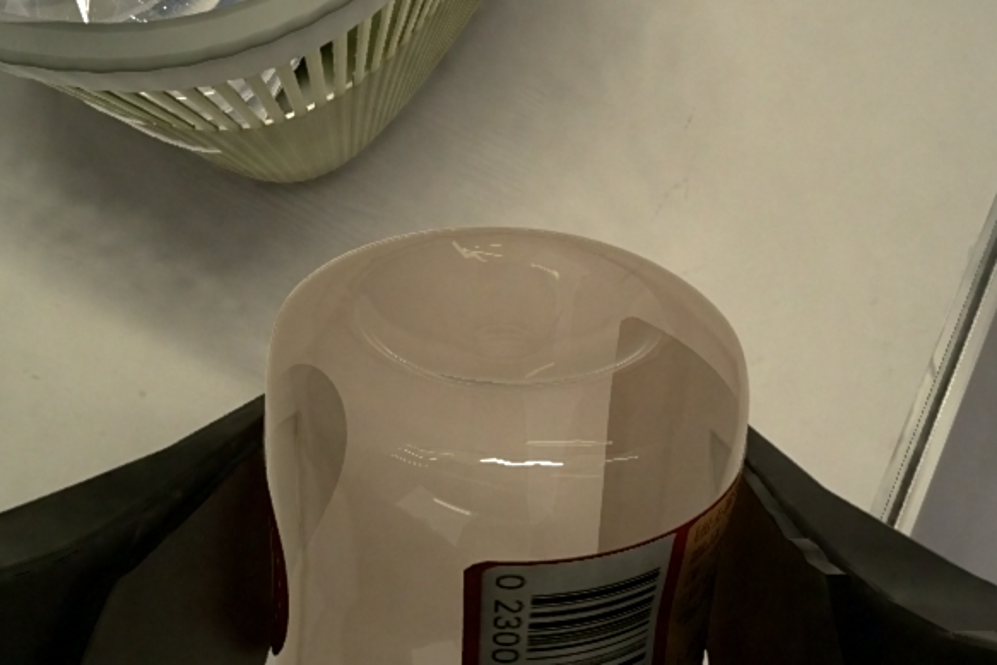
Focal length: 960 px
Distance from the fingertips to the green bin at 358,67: 120 mm.
